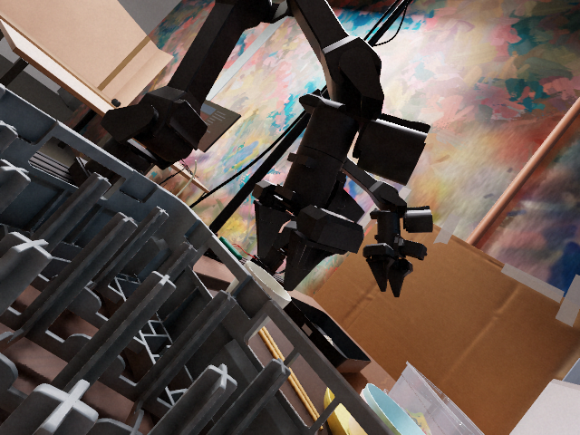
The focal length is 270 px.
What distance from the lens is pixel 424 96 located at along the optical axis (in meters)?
1.56

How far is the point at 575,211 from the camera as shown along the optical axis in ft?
3.44

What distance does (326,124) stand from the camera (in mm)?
291

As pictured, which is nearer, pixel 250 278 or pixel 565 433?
pixel 250 278

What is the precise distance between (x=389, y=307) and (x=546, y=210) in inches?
29.22

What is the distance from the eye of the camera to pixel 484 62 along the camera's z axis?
148.9 cm

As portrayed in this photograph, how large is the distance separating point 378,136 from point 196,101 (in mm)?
258

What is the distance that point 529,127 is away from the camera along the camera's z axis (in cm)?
124.9

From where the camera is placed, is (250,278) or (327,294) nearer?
(250,278)

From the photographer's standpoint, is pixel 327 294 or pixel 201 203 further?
pixel 201 203

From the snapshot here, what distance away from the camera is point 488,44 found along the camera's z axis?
1.53 meters

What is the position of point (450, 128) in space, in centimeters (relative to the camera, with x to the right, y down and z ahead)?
(84.1, -46.7, 140.8)

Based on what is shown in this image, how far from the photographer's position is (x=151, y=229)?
22.6 cm

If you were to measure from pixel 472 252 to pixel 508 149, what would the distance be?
0.55 m

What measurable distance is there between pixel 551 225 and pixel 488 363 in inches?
23.55

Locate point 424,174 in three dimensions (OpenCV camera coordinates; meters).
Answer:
(0.680, -0.218, 1.361)

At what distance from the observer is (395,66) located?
5.730 feet
